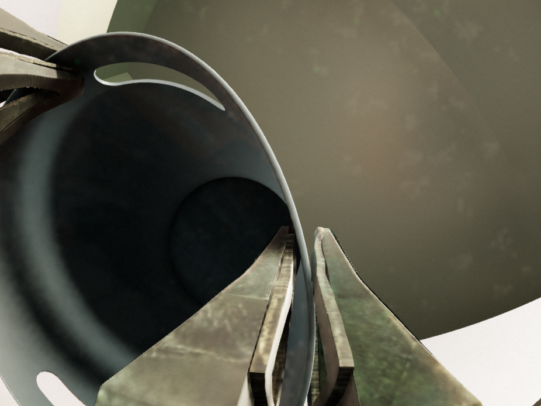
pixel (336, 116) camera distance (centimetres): 186.9
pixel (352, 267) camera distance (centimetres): 7.2
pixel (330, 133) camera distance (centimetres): 195.6
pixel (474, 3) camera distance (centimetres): 101.4
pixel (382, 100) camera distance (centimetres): 164.6
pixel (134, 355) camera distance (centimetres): 20.9
